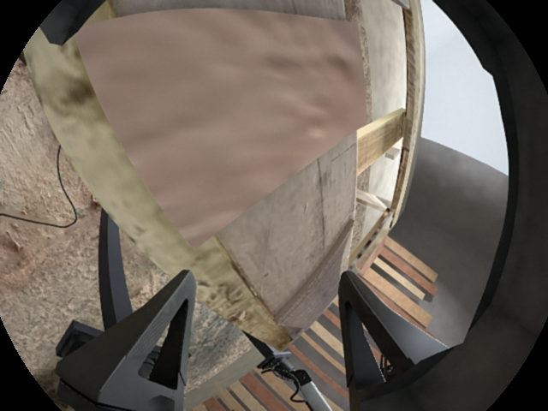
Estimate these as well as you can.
How far does the hand have to reach forward to get level with the surface at x=326, y=233? Round it. Write numbers in words.
Answer:
five inches
Are the gripper and the surface at x=160, y=102 aligned to within 2 inches?
Answer:
no
Based on this wrist cam shot, is the surface at x=326, y=233 left of where the TCP is now?
Answer:
no
Suppose you drive the end effector forward by 7 inches. Would you still come up short of the surface at x=301, y=314?
Answer:
no
hmm, the surface at x=301, y=314... left of my hand or right?
Answer:
right
would 0.4 inches of forward travel leave the gripper short of the surface at x=160, y=102
Answer:
yes
